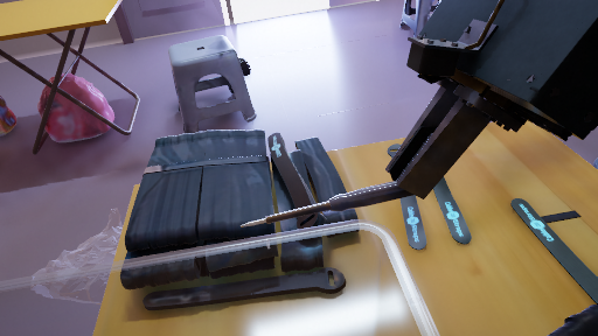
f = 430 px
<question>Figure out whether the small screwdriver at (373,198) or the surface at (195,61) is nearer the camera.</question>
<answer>I'd say the small screwdriver at (373,198).</answer>
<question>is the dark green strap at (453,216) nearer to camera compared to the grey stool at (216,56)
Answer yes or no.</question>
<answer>Yes.</answer>
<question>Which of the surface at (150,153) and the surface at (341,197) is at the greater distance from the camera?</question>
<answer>Looks like the surface at (150,153).</answer>
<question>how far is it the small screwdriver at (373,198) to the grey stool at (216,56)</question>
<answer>Straight line: 1.46 m.</answer>
